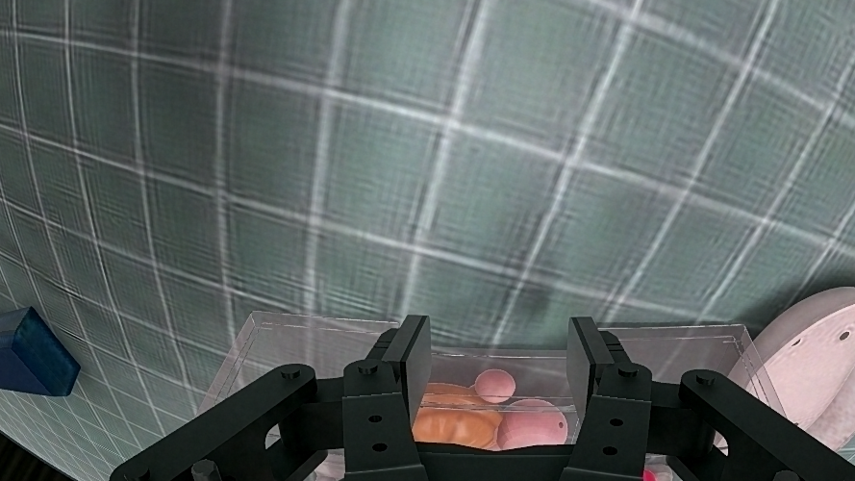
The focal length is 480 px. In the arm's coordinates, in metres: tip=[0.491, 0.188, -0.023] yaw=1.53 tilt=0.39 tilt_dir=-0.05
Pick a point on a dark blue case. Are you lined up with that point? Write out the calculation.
Dark blue case: at (16, 335)
Going straight down, the gripper lands at: (500, 291)
Error right in the image ≈ -0.300 m
Error up in the image ≈ -0.044 m
Image right, in the arm's axes = (cos(yaw), sin(yaw)) = (cos(1.53), sin(1.53)) = (0.041, 0.999)
Image up, in the arm's axes = (-sin(yaw), cos(yaw)) = (-0.999, 0.041)
Move = error right · image right + error up · image up = -0.300 · (0.041, 0.999) + (-0.044) · (-0.999, 0.041) = (0.032, -0.302) m
Target = tip + move = (0.491, 0.188) + (0.032, -0.302) = (0.523, -0.114) m
Distance to move = √(0.032² + (-0.302)²) = 0.304 m
Lined up (within 0.02 m)? 0.304 ≥ 0.02, so no
